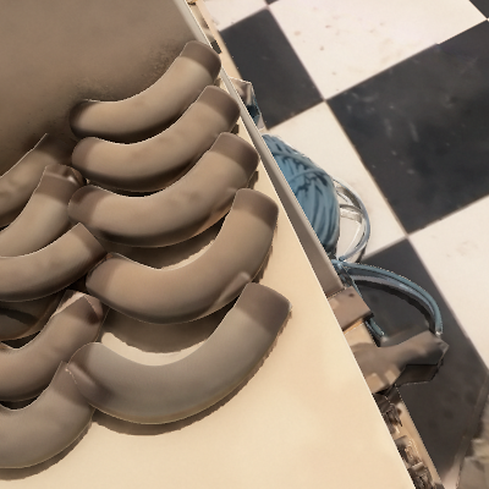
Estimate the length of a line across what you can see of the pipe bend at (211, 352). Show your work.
Real size ≈ 13.7 cm
Endpoints: (85, 400), (282, 325)
Size in the image = √((282 − 85)² + (400 − 325)²) = 211 px
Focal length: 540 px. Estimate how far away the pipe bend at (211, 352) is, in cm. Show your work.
Depth = focal length × real size / size in the image = 540 × 13.7 / 211 = 35.1 cm
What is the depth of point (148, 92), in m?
0.444
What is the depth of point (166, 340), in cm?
38.2
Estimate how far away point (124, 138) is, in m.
0.452
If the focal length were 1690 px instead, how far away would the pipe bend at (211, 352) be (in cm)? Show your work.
Depth = focal length × real size / size in the image = 1690 × 13.7 / 211 = 109.7 cm
